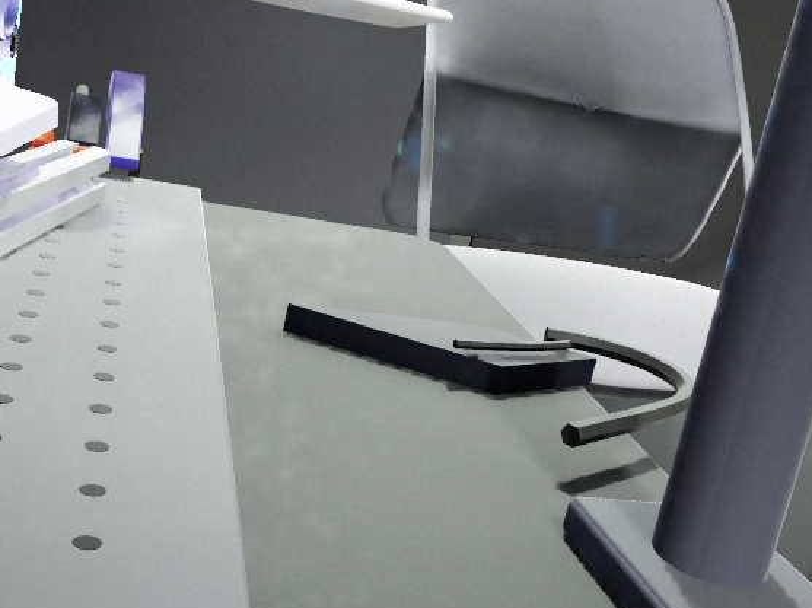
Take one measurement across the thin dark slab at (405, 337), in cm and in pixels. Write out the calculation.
Physical span: about 12.5 cm
Endpoints: (288, 304), (579, 386)
Span in pixels = sqrt((579 - 288)^2 + (386 - 304)^2) = 302 px
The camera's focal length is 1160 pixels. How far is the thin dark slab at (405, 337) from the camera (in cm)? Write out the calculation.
Depth = focal length * physical span / span in pixels = 1160 * 12.5 / 302 = 48.0 cm
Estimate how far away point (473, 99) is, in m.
1.436
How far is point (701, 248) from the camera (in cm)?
221.2
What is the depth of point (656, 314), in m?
1.311
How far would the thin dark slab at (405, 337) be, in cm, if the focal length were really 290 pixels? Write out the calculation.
Depth = focal length * physical span / span in pixels = 290 * 12.5 / 302 = 12.0 cm
